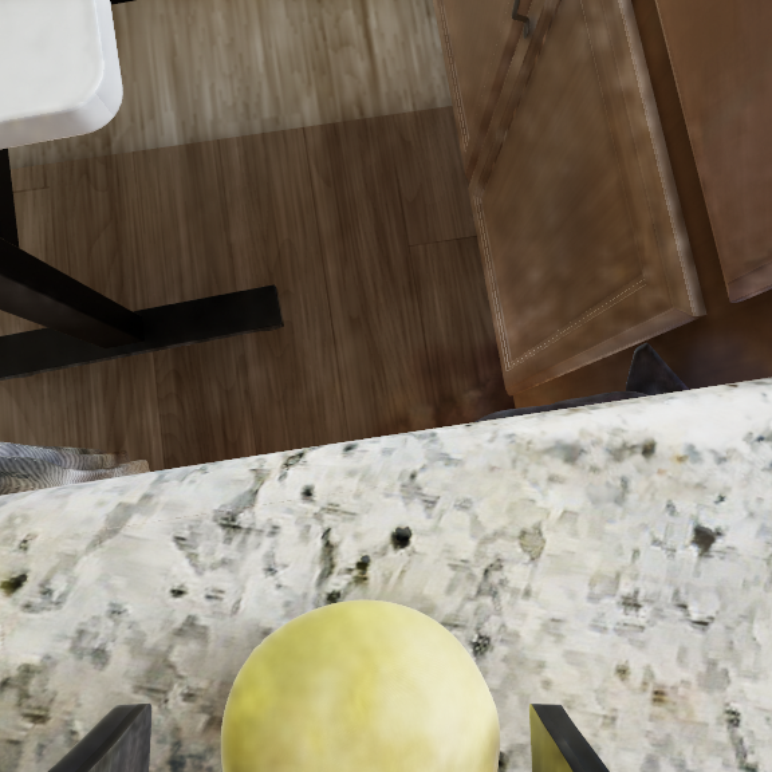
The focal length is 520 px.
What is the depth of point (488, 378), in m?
1.088
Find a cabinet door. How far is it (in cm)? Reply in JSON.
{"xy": [615, 260], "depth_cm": 50.9}
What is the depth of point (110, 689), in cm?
15.5
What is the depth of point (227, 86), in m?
1.173
